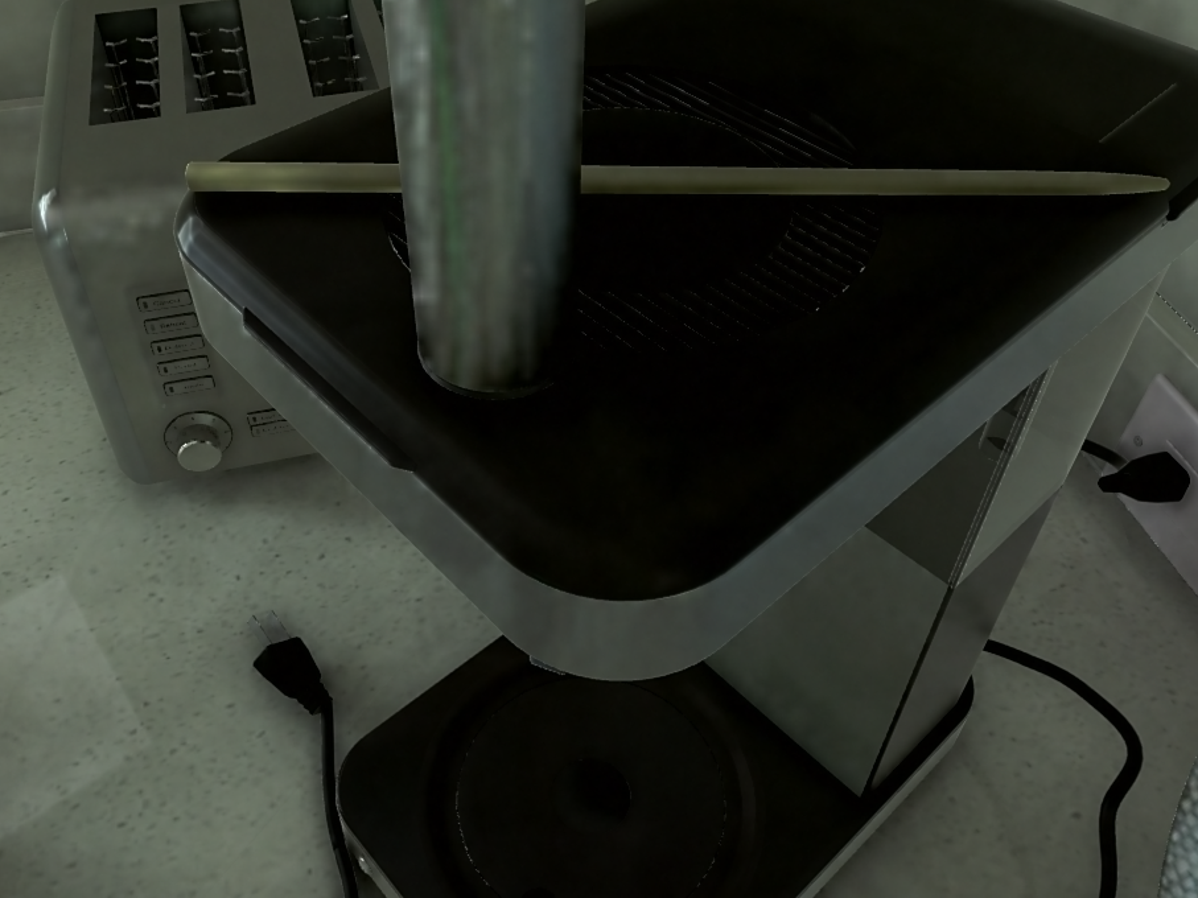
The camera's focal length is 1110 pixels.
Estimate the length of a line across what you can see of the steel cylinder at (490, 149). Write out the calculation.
Physical size ≈ 3.0 cm
Endpoints: (397, 149), (581, 149)
Apparent size = 581 - 397 = 184 px
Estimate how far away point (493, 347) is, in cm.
20.0
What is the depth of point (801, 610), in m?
0.440
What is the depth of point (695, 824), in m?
0.467
